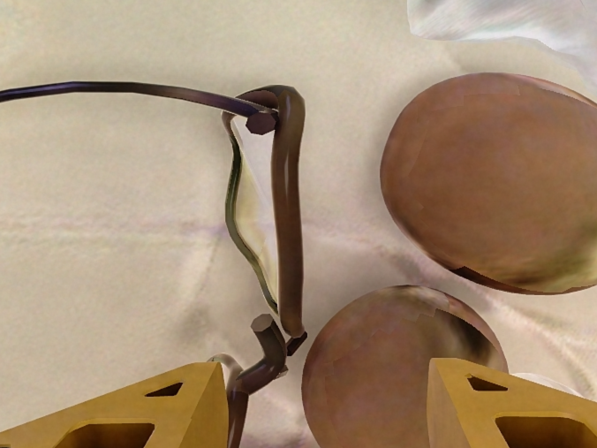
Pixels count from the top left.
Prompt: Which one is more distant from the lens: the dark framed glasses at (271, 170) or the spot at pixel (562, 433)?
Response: dark framed glasses at (271, 170)

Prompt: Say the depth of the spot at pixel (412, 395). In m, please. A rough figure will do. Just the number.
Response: 0.15

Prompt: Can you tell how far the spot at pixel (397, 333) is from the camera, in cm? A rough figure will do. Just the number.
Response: 15

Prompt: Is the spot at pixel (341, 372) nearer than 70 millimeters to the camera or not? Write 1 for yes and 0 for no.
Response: 0

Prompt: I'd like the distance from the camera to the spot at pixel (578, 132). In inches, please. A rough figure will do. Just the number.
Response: 6

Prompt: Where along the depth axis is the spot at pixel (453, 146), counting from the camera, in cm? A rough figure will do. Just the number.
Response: 14

